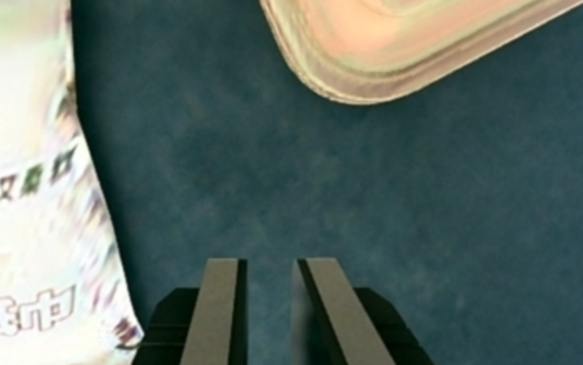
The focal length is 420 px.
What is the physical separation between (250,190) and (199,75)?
6.6cm

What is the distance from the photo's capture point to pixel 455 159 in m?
0.247

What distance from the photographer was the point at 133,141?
0.677 feet

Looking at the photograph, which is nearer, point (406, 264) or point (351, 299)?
point (351, 299)

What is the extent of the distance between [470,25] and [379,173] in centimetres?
9.6

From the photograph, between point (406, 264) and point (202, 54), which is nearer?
point (202, 54)

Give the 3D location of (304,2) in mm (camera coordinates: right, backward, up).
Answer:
(4, -148, 64)

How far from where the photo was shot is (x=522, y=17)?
169 millimetres

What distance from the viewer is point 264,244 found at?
0.236 meters

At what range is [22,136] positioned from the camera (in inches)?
6.56

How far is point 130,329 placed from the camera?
0.702 ft

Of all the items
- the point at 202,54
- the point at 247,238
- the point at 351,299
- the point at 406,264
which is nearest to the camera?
the point at 351,299

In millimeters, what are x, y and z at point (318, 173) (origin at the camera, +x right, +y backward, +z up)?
(13, -232, 5)

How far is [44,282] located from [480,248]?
24.1 centimetres

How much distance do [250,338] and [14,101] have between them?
0.588 ft

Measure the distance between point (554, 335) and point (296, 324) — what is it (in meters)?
0.290

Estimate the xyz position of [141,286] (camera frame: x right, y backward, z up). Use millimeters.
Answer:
(-86, -227, -59)

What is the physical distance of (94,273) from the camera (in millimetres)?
194

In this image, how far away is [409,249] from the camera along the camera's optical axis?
25.6 cm

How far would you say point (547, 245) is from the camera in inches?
10.85

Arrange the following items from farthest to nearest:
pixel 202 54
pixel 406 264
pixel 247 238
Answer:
pixel 406 264
pixel 247 238
pixel 202 54

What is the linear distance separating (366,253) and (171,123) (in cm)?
13.4
